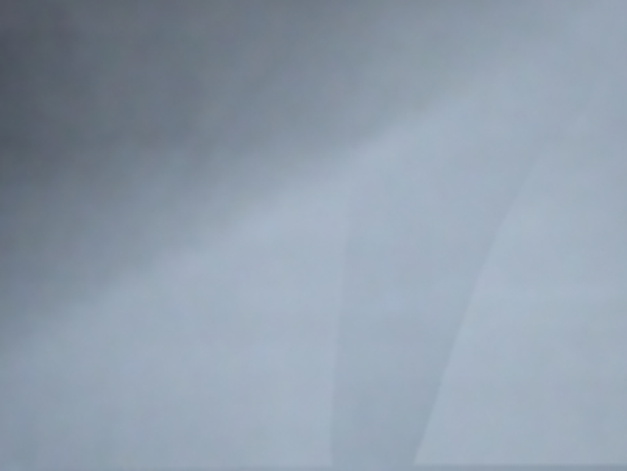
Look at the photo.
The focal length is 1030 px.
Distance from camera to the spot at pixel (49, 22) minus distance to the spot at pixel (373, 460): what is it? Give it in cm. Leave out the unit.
-2.6
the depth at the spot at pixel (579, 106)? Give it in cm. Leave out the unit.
3.8
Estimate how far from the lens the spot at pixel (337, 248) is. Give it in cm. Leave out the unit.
4.3
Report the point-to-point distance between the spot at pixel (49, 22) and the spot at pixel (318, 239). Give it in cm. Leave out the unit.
1.5
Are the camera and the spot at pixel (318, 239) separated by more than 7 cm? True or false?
False
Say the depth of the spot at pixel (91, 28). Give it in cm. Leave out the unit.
3.4
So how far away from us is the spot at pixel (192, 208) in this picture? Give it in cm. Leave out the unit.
4.1
